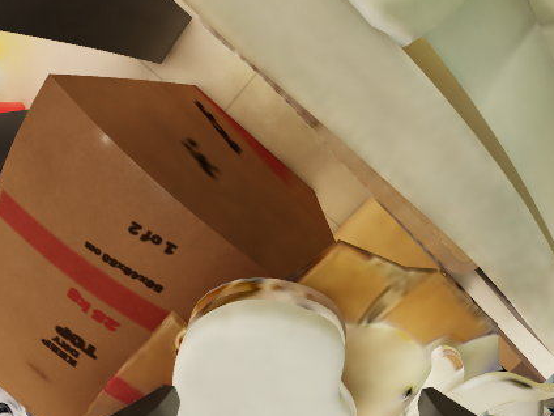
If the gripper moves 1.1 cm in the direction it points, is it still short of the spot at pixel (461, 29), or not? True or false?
True.
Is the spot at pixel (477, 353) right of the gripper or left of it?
Right.
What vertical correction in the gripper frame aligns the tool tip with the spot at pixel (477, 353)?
Down: 8.0 cm.
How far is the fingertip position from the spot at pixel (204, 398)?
8.8 cm.
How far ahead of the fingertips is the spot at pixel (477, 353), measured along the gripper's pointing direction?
9.4 cm.
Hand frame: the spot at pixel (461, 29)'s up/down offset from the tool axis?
Up: 12.2 cm.
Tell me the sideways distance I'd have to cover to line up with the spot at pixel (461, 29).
Right: 5.2 cm.
